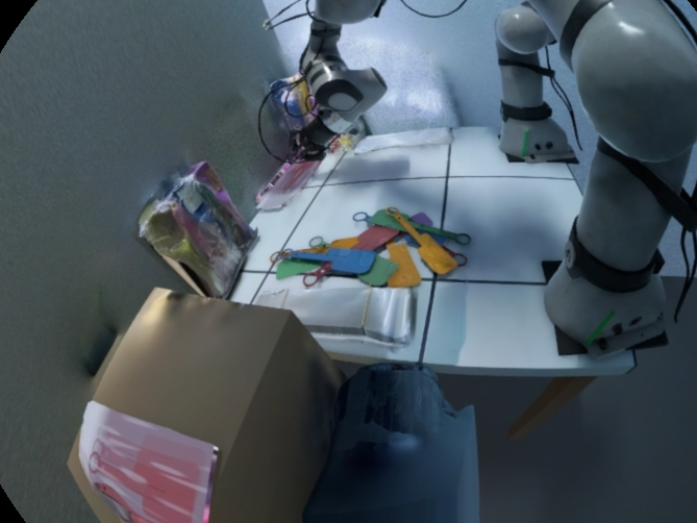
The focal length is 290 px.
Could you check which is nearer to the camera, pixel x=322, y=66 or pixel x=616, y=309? Between pixel x=322, y=66 and pixel x=616, y=309, the one that comes first in depth is pixel x=616, y=309.
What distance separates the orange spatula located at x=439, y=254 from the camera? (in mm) The camera sees the orange spatula located at x=439, y=254 at a depth of 482 millimeters.
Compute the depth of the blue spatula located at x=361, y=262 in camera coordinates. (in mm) In camera coordinates, the blue spatula located at x=361, y=262 has a depth of 519 millimeters.
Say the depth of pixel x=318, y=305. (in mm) The camera sees pixel x=318, y=305 at a depth of 470 millimeters.
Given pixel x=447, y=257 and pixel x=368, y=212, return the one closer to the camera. Between pixel x=368, y=212 and pixel x=447, y=257, the nearer to the camera turns out to be pixel x=447, y=257.
